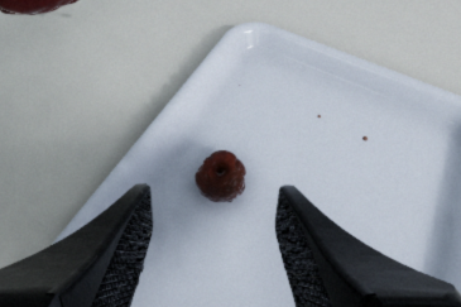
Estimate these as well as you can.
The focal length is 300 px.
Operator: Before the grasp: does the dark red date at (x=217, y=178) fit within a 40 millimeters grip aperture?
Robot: yes
